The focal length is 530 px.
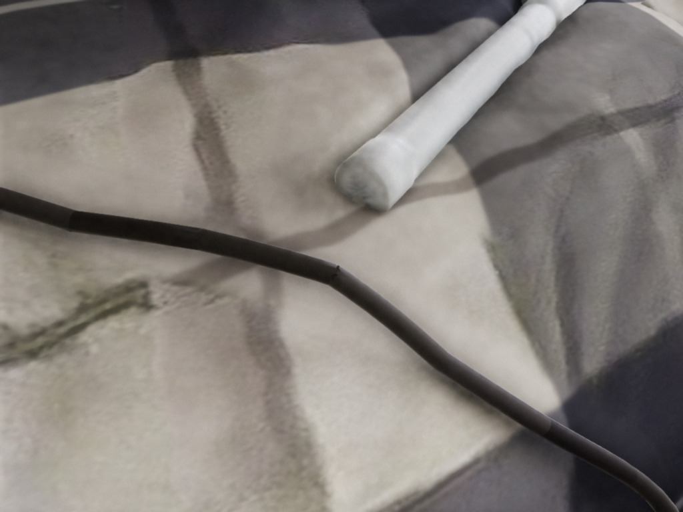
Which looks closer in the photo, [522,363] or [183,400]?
[183,400]

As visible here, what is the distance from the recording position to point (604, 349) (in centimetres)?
16.8

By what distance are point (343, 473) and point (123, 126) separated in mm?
119

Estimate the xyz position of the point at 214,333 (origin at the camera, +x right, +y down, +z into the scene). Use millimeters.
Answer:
(-33, 20, 140)

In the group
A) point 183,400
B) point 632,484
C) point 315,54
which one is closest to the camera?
point 183,400

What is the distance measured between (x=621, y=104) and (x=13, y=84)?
0.699 feet

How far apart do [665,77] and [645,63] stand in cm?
1.1

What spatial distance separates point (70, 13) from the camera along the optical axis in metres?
0.196

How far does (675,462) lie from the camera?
177 mm

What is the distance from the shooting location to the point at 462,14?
23.2 cm

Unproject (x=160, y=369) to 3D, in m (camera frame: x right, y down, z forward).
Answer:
(-0.045, 0.028, 0.132)

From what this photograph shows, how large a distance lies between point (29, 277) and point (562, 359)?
15.2 cm

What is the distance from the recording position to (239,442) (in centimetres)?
12.9

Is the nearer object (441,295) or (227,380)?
(227,380)

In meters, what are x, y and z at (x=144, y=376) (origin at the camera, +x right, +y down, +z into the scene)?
(-0.048, 0.030, 0.131)

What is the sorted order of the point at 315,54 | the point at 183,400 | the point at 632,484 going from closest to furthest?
the point at 183,400, the point at 632,484, the point at 315,54

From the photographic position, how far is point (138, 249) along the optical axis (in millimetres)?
147

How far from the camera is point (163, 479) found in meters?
0.122

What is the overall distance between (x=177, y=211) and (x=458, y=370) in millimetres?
92

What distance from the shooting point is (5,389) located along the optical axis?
0.122 meters

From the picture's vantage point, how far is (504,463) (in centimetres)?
14.9

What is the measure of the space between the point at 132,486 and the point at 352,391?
0.185 feet
